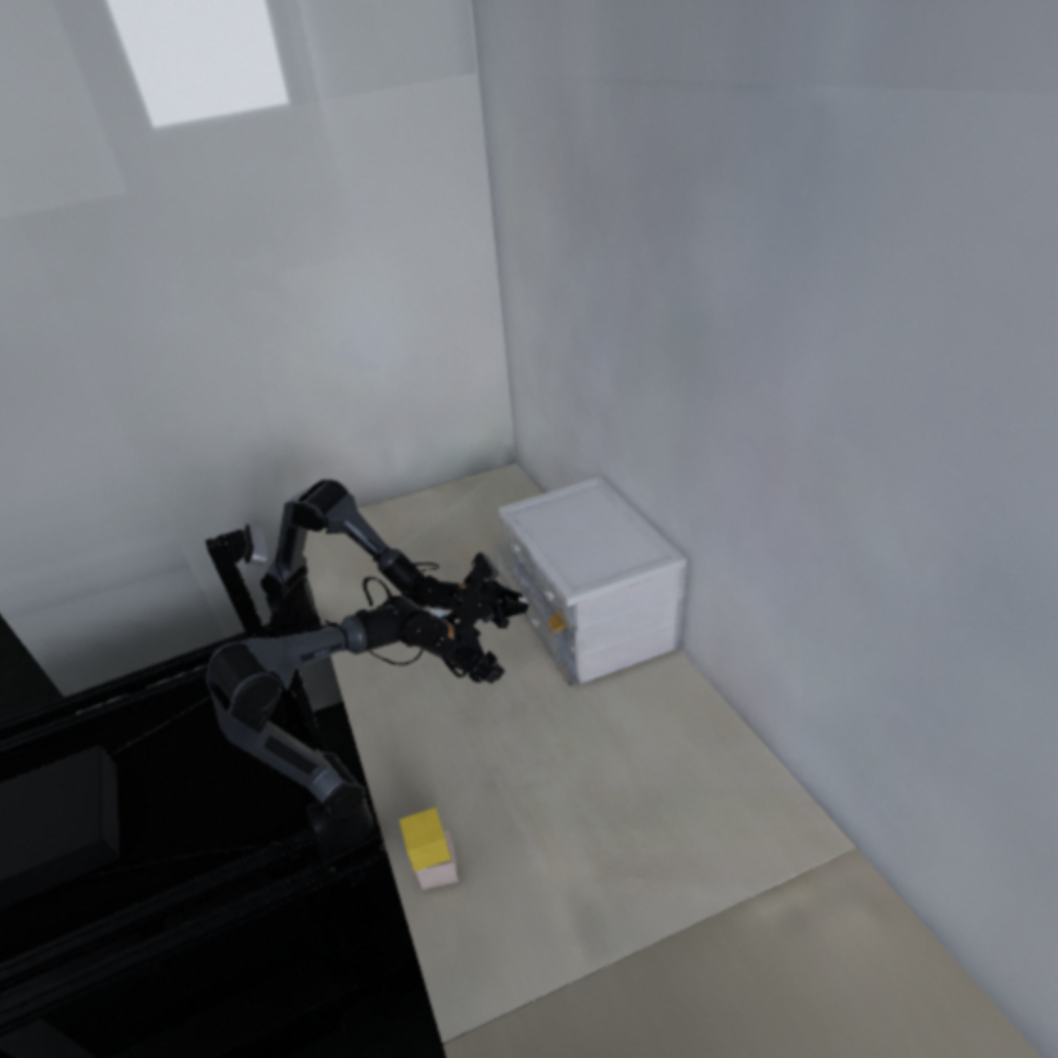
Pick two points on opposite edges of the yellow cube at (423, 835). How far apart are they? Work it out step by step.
Actual span ~ 8.1 cm
Edge pixels: (417, 814), (432, 864)
Span in pixels = sqrt((432 - 417)**2 + (864 - 814)**2) = 52 px
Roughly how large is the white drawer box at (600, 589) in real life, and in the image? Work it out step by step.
Actual span ~ 41.3 cm
Edge pixels: (563, 488), (628, 665)
Span in pixels = sqrt((628 - 563)**2 + (665 - 488)**2) = 189 px
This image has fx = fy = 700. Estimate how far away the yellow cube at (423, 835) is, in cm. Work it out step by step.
Depth = focal length * actual span / span in pixels = 700 * 8.1 / 52 = 109.0 cm
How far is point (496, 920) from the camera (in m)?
1.072
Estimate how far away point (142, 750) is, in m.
1.434
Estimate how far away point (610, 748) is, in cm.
128.7
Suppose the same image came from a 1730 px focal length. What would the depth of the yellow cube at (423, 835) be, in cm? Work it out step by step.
Depth = focal length * actual span / span in pixels = 1730 * 8.1 / 52 = 269.5 cm
